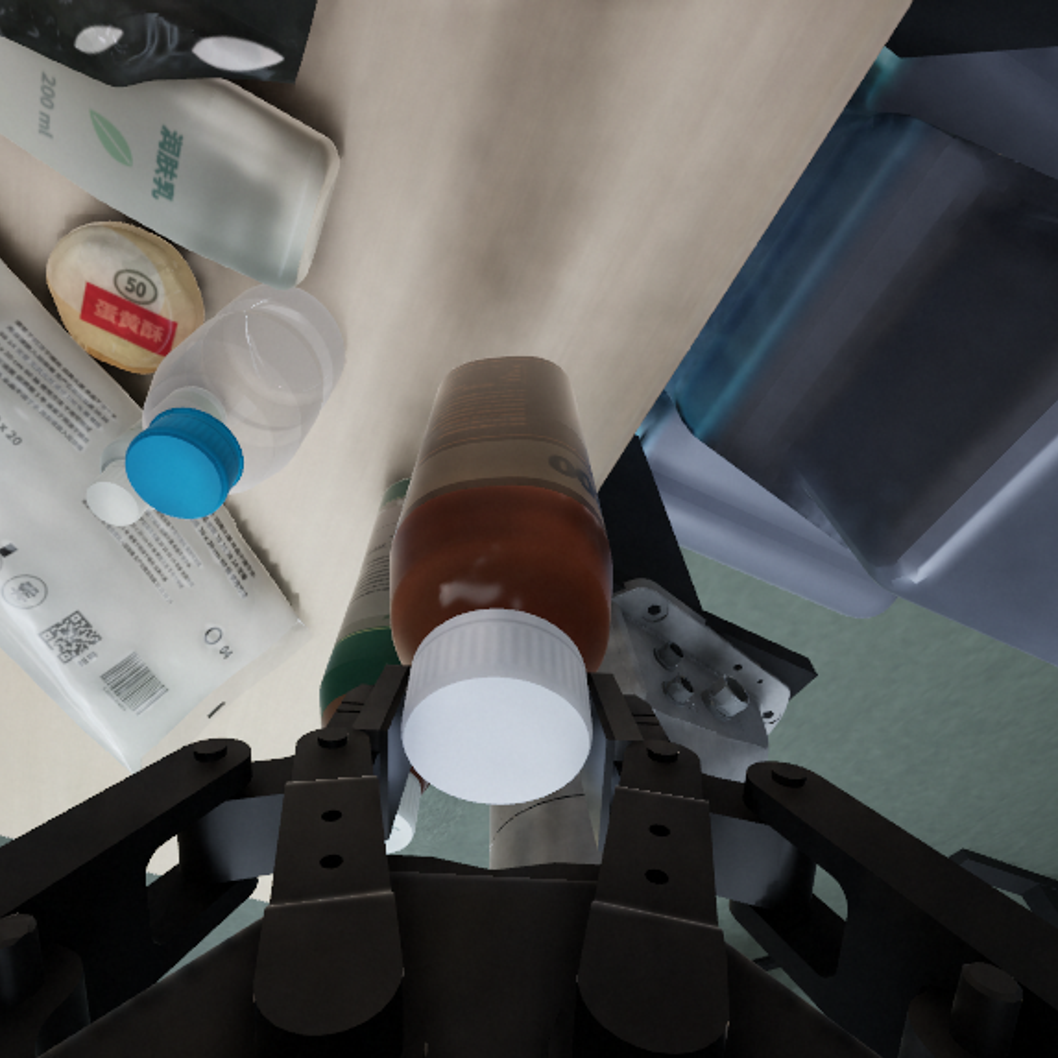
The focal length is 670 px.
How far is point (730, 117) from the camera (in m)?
0.288
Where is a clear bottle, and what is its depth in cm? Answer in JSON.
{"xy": [272, 351], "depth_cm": 26.7}
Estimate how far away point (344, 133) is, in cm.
29.6
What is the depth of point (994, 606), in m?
0.402
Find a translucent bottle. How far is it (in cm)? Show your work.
Location: (167, 172)
Edge pixels: (103, 202), (171, 79)
Apparent span = √((171 - 103)² + (202 - 79)²) = 141 px
Actual span ≈ 5.7 cm
Distance = focal length × actual span / apparent span = 670 × 5.7 / 141 = 27.1 cm
